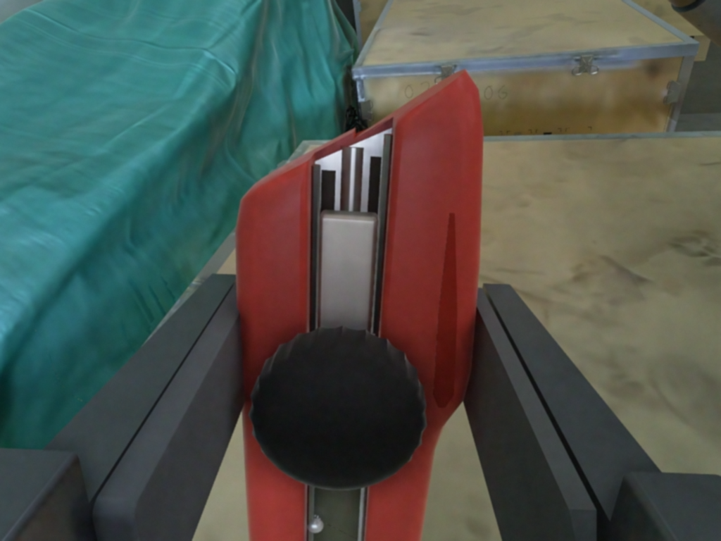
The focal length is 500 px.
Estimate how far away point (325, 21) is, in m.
1.06
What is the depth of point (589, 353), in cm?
36.6
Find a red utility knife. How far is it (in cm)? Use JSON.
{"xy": [388, 208], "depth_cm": 5.9}
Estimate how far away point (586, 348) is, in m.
0.37
